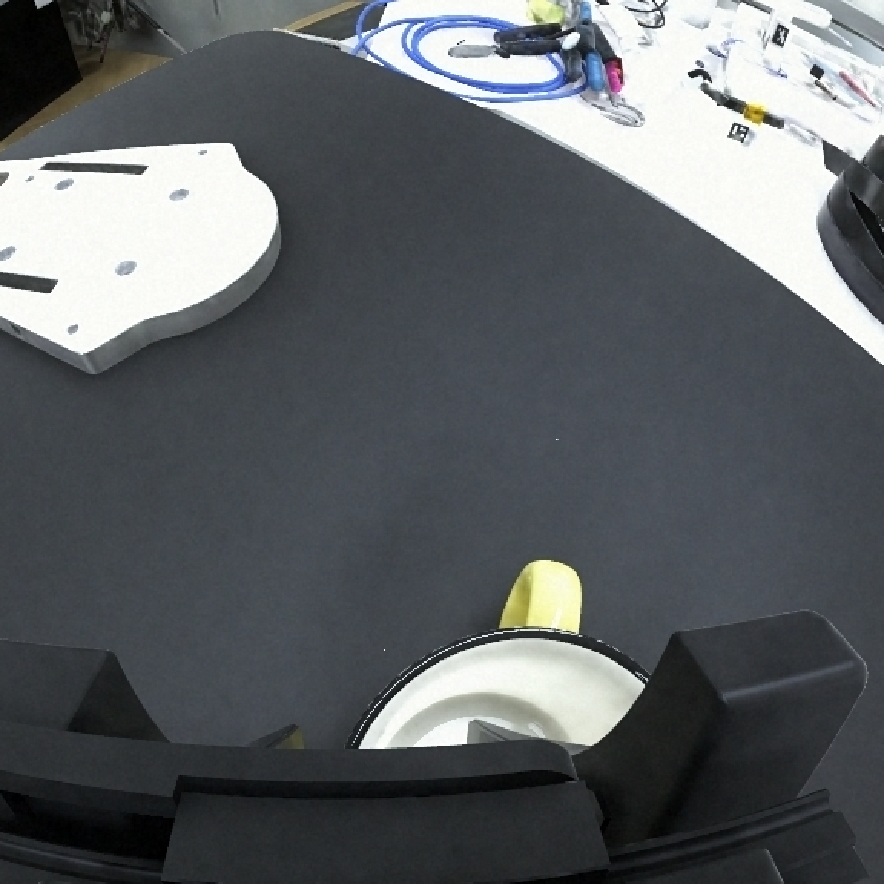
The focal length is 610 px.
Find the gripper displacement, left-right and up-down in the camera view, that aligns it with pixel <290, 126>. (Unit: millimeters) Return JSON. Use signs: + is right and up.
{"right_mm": -60, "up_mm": 188}
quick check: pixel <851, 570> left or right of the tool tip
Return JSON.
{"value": "right"}
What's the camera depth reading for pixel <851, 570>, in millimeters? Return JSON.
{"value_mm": 242}
